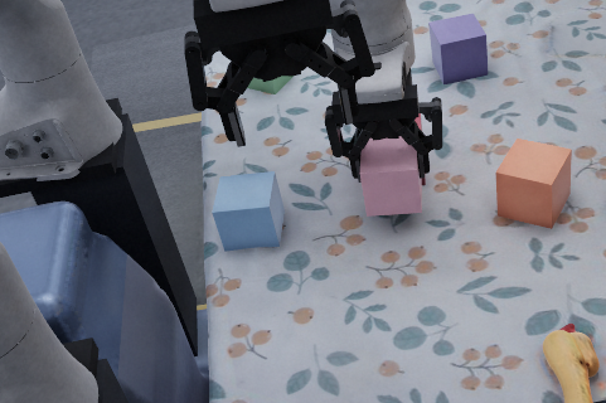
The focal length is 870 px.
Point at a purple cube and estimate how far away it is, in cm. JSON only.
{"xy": [457, 42], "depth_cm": 126.8}
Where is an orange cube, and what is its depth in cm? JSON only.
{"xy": [544, 178], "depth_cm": 101.1}
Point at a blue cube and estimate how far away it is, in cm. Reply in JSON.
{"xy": [257, 210], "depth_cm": 104.3}
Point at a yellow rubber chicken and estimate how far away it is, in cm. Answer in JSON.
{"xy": [568, 353], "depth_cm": 86.3}
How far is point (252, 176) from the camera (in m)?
1.09
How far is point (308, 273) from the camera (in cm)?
104.1
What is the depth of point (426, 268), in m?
1.02
